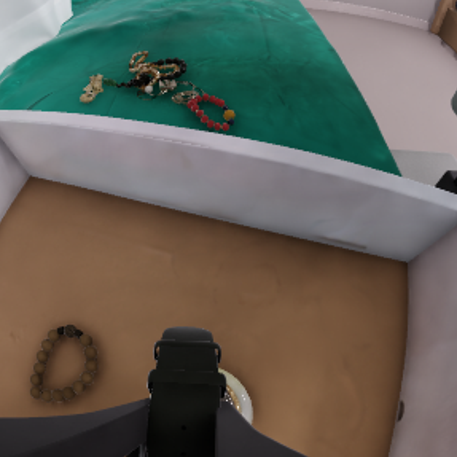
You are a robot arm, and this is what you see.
The axial distance from the jaws to the red bead bracelet at (190, 104) is 28.1 cm.
To reach the brown wooden bead bracelet at (46, 347), the hand has to go left.
The approach depth from the fingertips to the brown wooden bead bracelet at (46, 347) is about 13.9 cm.
The gripper's vertical error to the red bead bracelet at (190, 104), expressed in its own frame, is 22.3 cm up.
